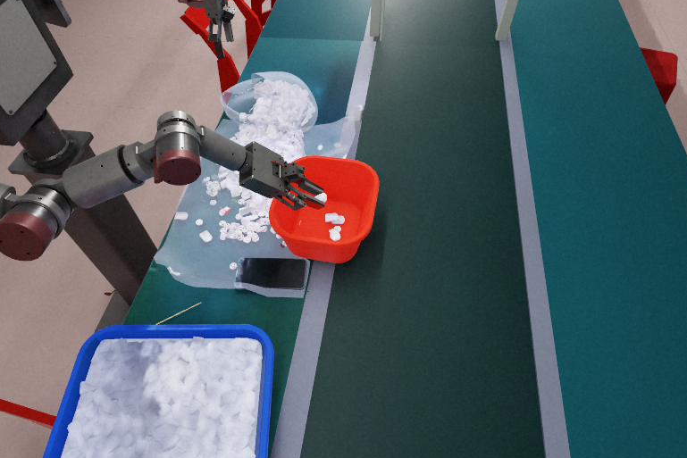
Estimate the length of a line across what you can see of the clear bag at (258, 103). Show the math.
Physical span ≈ 28.9 cm
Opposite edges: (221, 103), (316, 103)
Span in the image = 316 - 221 = 95 px
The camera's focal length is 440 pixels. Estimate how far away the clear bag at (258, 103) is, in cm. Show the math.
Depth = focal length * physical span / span in the image = 440 * 28.9 / 95 = 133.9 cm
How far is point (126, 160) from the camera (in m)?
0.690
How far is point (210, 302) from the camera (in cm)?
100.1
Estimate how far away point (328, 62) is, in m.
1.534
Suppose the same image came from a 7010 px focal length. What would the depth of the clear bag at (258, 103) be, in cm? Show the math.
Depth = focal length * physical span / span in the image = 7010 * 28.9 / 95 = 2132.5 cm
